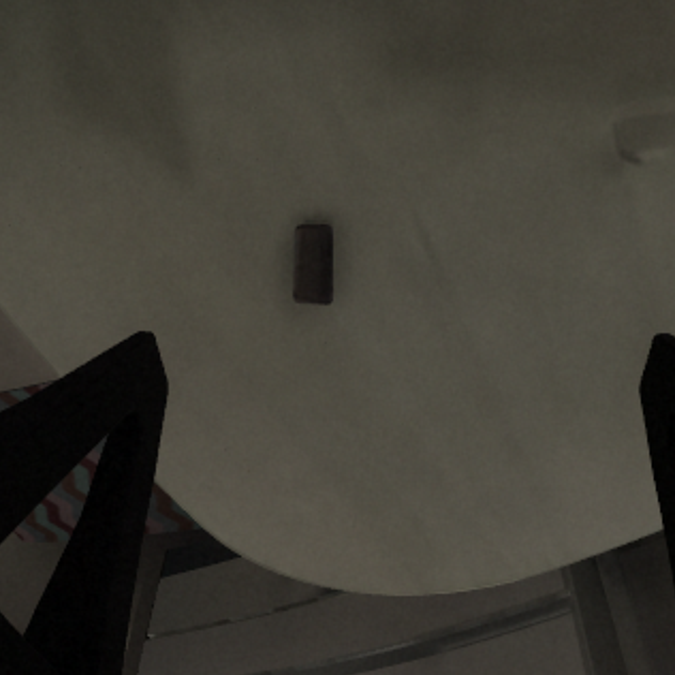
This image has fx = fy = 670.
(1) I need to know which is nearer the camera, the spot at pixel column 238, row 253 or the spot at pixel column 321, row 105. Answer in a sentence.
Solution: Between the spot at pixel column 238, row 253 and the spot at pixel column 321, row 105, the one that comes first in depth is the spot at pixel column 321, row 105.
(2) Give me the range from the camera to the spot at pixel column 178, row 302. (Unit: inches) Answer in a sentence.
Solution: The distance between the lens and the spot at pixel column 178, row 302 is 6.4 inches.
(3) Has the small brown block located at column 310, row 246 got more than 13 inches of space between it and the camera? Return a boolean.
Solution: false
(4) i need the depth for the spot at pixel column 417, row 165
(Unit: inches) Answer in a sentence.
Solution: From where the picture was taken, the spot at pixel column 417, row 165 is about 5.4 inches away.
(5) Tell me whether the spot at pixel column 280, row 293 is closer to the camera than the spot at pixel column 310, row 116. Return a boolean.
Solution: false
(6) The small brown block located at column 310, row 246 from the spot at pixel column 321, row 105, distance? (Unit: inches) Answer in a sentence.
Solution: The small brown block located at column 310, row 246 and the spot at pixel column 321, row 105 are 1.2 inches apart.
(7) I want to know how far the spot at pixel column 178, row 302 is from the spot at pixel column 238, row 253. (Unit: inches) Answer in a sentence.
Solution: The vector from the spot at pixel column 178, row 302 to the spot at pixel column 238, row 253 has a length of 0.9 inches.
